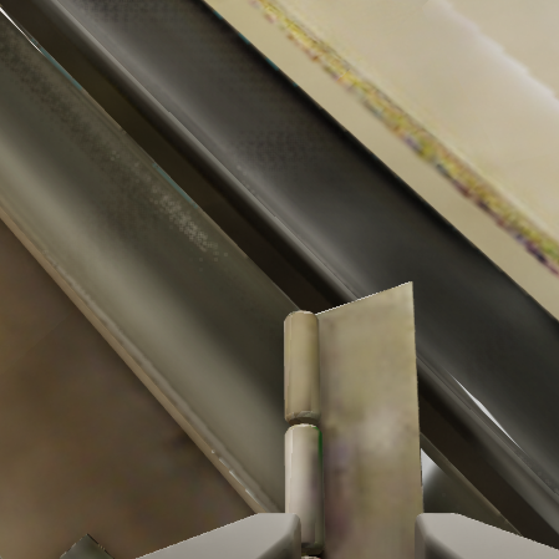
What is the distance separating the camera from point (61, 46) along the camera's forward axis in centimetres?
19.2

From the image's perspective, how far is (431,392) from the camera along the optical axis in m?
0.153

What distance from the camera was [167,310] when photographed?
0.493ft

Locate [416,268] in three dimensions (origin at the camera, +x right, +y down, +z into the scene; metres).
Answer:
(0.022, -0.002, 0.158)

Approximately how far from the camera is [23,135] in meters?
0.164

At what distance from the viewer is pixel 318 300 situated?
6.55 inches

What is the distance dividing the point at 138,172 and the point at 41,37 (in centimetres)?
5.5

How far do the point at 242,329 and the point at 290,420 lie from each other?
4.2 centimetres

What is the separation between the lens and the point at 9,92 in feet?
0.550

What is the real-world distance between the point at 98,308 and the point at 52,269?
13 millimetres

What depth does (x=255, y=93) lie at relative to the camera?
17.4 cm

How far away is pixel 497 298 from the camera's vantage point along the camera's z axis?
6.16 inches

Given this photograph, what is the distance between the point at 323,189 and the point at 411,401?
0.062 meters

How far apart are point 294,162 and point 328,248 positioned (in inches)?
0.70

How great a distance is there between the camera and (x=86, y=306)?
0.154 m

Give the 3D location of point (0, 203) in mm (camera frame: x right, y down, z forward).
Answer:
(-44, -12, 161)

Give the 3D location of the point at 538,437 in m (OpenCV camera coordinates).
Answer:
(0.038, 0.023, 0.145)

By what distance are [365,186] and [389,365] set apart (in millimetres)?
60
